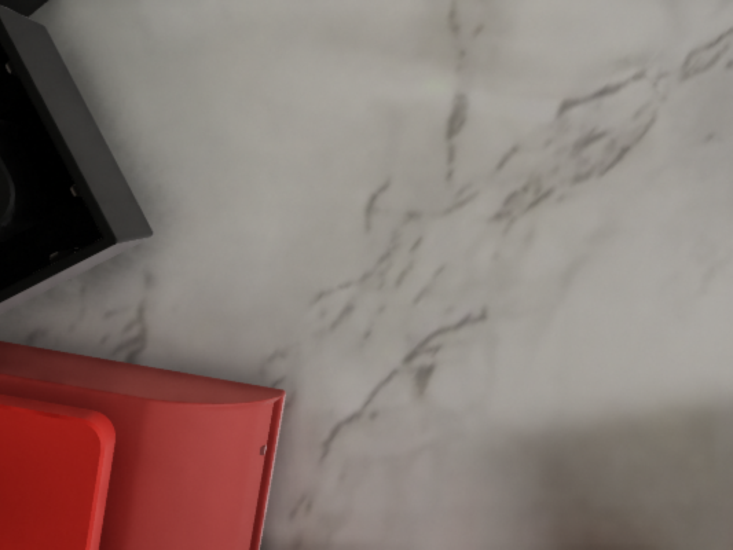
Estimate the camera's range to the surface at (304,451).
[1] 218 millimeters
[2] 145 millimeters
[2] 145 millimeters
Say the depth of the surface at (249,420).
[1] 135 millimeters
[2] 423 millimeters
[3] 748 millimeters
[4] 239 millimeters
[1] 135 millimeters
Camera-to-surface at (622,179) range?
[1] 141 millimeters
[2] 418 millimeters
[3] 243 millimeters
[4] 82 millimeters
[1] 141 millimeters
